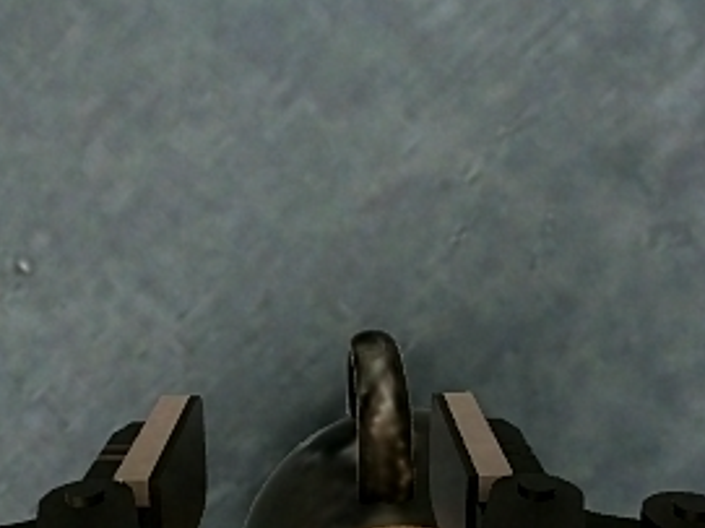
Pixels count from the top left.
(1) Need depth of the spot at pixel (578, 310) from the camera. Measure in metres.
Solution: Its depth is about 0.241 metres.
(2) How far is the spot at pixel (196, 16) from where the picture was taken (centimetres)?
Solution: The spot at pixel (196, 16) sits about 24.3 centimetres away.
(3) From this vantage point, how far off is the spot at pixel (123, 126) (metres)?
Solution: The spot at pixel (123, 126) sits about 0.246 metres away.
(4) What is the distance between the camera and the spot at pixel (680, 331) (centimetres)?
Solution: Close to 24.0 centimetres.
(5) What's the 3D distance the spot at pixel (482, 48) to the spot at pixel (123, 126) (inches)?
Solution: Straight line: 4.1 inches.
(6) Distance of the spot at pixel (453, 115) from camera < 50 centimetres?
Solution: Yes.
